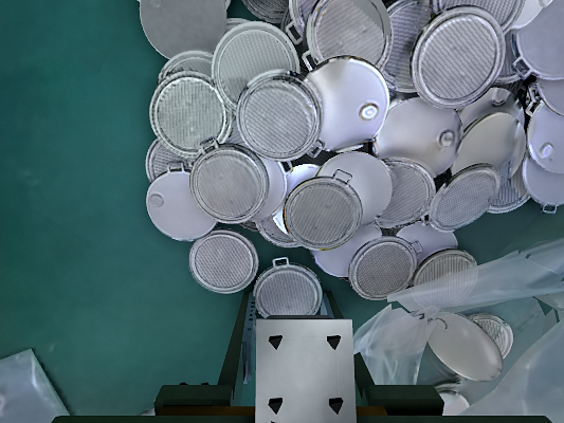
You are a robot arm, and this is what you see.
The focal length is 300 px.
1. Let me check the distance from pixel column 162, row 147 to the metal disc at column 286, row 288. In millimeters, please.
Around 106mm
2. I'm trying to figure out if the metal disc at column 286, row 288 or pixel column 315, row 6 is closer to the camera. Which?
Pixel column 315, row 6
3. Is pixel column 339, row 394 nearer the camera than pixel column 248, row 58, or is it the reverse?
Pixel column 339, row 394
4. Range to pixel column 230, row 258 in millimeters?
Around 178mm
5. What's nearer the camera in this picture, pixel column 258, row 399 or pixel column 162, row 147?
Pixel column 258, row 399
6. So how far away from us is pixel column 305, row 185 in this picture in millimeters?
Around 154mm
